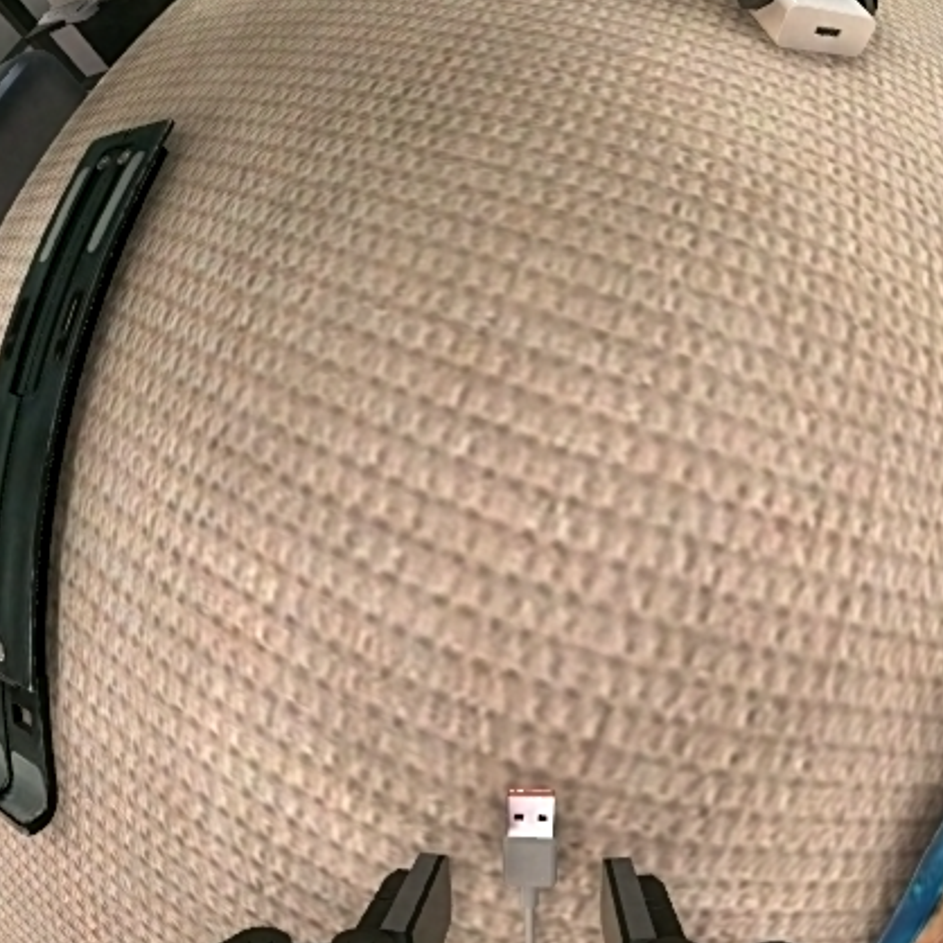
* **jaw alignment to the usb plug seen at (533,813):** Right by 0.2 centimeters, up by 2.1 centimeters
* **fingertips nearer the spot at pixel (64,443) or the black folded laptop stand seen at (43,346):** The spot at pixel (64,443)
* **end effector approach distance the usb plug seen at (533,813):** 0.9 centimeters
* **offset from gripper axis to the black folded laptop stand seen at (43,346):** Left by 18.4 centimeters, up by 16.0 centimeters
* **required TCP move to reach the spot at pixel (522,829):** Left by 0.1 centimeters, up by 1.6 centimeters, forward by 0.9 centimeters
